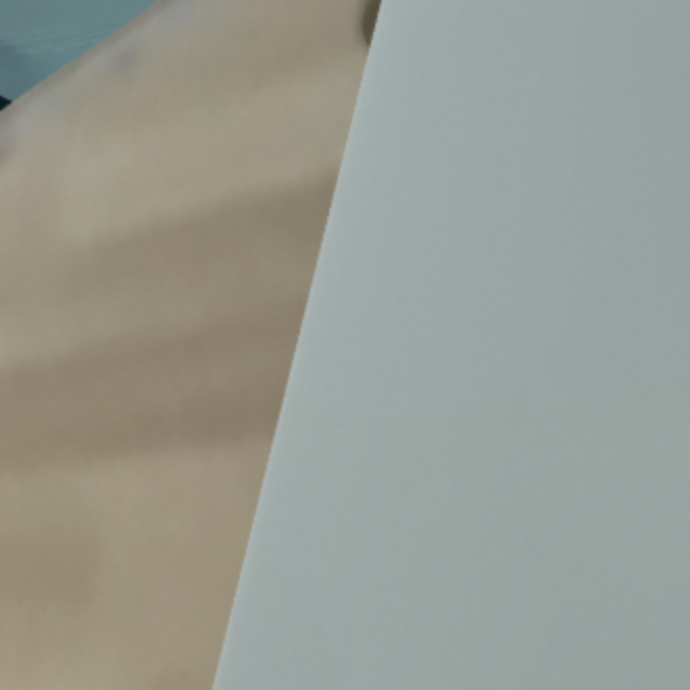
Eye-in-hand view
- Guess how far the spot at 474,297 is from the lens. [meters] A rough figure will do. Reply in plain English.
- In camera coordinates, the spot at 474,297 has a depth of 0.15 m.
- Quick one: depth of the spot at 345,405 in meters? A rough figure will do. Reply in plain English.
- The depth of the spot at 345,405 is 0.15 m.
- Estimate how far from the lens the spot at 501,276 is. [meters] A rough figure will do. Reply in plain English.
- In this image, the depth of the spot at 501,276 is roughly 0.14 m.
